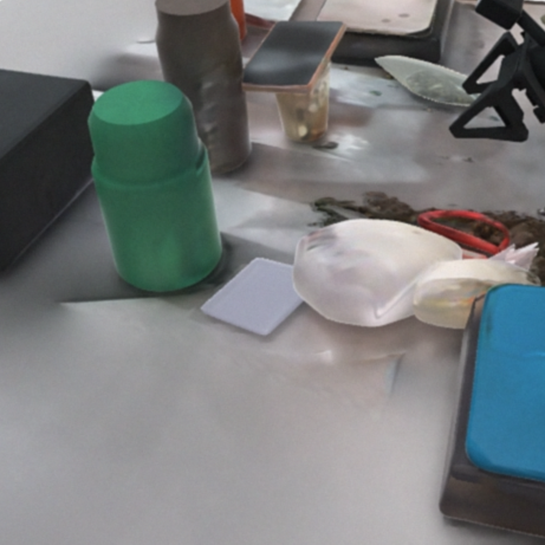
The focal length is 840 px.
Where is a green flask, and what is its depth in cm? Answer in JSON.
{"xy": [177, 198], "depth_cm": 72.4}
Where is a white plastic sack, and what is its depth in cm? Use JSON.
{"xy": [365, 264], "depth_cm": 68.7}
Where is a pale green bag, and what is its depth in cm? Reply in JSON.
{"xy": [439, 79], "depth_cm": 99.9}
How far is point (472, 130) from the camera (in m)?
0.893
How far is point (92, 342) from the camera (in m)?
0.737
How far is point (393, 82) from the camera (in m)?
1.063
